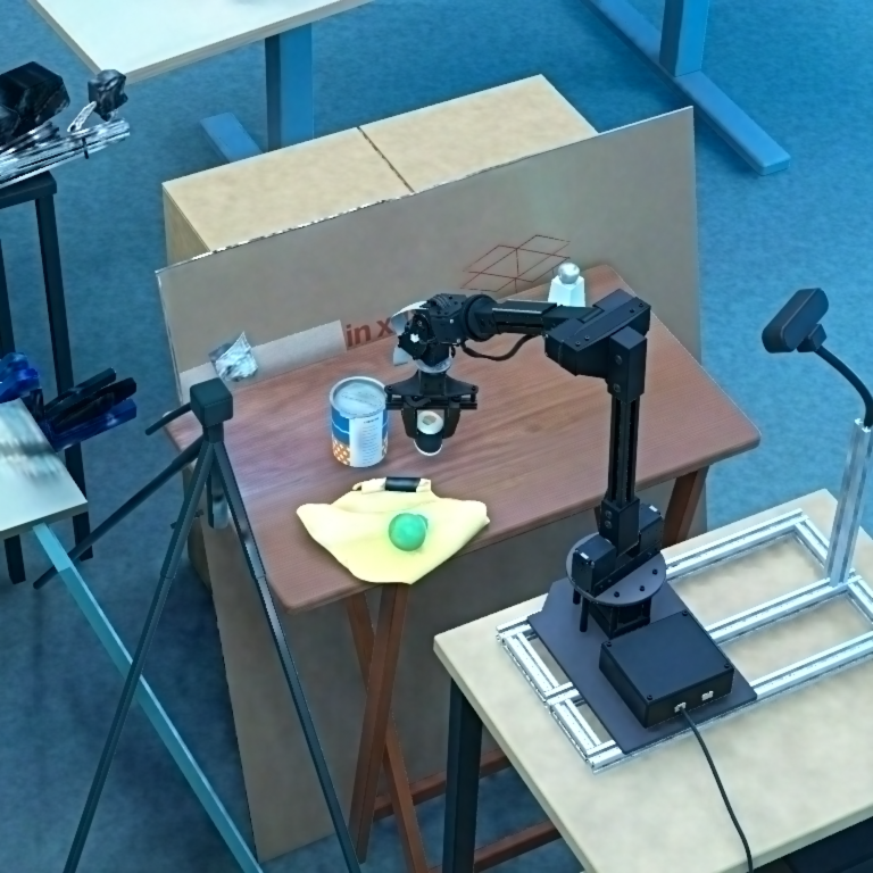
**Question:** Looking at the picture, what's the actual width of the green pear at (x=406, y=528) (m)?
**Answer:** Around 0.04 m.

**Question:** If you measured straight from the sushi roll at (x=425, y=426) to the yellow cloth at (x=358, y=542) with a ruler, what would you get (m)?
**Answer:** Around 0.15 m.

